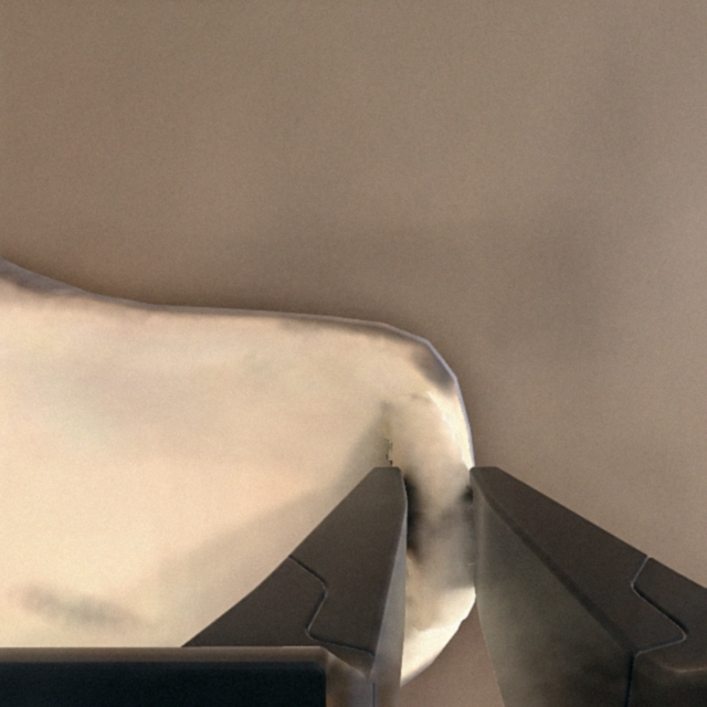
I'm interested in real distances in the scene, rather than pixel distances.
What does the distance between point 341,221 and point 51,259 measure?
2.19 inches

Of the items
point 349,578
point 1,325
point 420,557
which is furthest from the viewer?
point 1,325

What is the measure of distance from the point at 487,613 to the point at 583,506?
0.049m

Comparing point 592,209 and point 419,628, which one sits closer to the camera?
point 419,628

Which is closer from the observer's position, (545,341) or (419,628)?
(419,628)

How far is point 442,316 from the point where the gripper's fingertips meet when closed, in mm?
42

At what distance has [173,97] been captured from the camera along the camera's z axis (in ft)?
0.462

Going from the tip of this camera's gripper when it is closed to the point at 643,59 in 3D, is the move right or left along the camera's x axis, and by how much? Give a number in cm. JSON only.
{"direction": "right", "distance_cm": 4.5}

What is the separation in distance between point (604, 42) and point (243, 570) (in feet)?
0.386

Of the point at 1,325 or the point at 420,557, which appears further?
the point at 1,325

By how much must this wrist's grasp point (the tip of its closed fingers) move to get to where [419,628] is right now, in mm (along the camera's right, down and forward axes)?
(-1, 19, 2)

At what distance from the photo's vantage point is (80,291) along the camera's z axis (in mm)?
132

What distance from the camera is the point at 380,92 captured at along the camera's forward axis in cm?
14.0

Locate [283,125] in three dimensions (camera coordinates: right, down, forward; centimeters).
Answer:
(-1.3, -4.4, 14.0)

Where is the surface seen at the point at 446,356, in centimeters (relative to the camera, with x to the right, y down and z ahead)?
(1.7, 0.1, 13.6)

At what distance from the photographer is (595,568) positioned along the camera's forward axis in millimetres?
69

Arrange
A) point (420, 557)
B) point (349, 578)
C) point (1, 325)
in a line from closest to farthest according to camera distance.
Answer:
point (349, 578) < point (420, 557) < point (1, 325)

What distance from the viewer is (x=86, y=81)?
0.141 meters

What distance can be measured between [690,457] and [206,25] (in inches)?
4.84

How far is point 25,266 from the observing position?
13.8 cm

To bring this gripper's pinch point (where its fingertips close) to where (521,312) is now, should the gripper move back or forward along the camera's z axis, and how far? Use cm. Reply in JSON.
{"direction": "forward", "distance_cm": 2.9}

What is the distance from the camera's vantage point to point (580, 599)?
2.51 inches

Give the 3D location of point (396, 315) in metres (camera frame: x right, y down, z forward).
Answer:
(0.008, -0.007, 0.137)

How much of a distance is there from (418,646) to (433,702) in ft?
0.086

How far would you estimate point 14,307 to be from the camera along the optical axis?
12.4cm

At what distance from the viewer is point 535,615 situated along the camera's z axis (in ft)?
0.245
